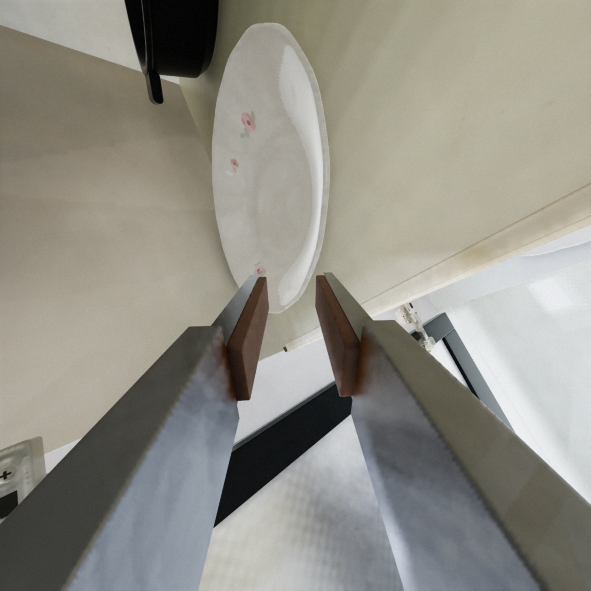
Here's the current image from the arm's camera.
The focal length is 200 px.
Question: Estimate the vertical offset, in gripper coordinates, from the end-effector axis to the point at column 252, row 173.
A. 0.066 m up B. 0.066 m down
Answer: A

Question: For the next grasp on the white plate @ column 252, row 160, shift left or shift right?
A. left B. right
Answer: A

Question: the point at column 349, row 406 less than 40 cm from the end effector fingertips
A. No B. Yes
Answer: B

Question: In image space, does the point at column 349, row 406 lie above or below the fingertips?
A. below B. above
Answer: A

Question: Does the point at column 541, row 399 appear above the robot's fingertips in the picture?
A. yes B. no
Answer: B

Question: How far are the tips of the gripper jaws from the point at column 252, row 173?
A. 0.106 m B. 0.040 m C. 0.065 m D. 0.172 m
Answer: D

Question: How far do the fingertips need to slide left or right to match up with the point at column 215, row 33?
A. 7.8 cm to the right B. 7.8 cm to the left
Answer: B

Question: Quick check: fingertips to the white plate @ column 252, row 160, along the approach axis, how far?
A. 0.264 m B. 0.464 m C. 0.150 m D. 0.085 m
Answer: C

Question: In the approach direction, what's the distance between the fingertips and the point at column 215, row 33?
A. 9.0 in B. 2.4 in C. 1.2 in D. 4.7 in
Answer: A

